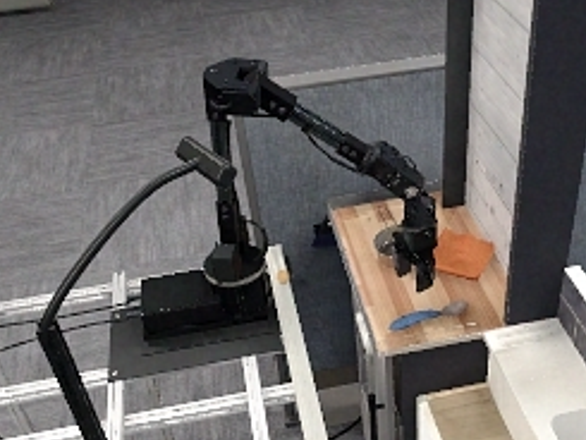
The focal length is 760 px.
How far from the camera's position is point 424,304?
1.175m

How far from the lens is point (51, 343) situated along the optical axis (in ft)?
2.747

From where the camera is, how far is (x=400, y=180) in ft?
3.382

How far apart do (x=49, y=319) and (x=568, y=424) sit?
0.667 m

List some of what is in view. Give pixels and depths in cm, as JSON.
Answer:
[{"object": "orange cloth", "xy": [465, 249], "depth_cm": 126.2}]

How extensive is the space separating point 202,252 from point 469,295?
4.335 ft

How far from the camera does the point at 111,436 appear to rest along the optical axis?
1.035 metres

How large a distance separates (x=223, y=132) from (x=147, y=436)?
1018 mm

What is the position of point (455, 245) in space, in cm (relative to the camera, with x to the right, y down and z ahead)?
(27.6, 4.3, 127.5)

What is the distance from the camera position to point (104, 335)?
2110 mm

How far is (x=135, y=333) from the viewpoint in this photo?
1.197m

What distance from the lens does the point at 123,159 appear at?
2.912 meters

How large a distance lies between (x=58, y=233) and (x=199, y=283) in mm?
1489

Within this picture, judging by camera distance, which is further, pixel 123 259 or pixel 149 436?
pixel 123 259

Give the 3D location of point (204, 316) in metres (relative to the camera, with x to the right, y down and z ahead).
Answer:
(-0.132, 0.148, 1.162)

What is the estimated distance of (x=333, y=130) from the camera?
1.015 metres
